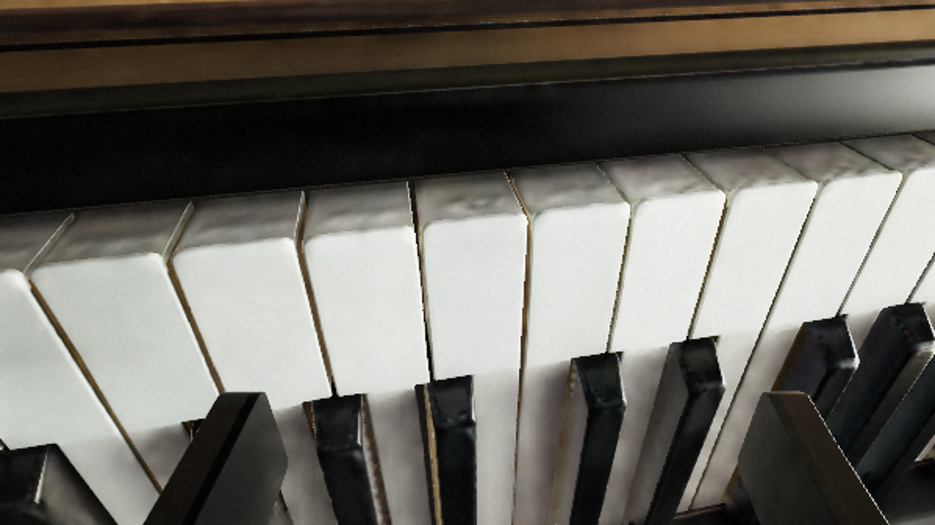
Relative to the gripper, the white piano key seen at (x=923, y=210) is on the right.
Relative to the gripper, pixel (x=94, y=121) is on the left.
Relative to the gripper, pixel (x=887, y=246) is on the right.
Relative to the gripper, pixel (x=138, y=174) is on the left.
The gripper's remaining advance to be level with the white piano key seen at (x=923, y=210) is 44 millimeters.
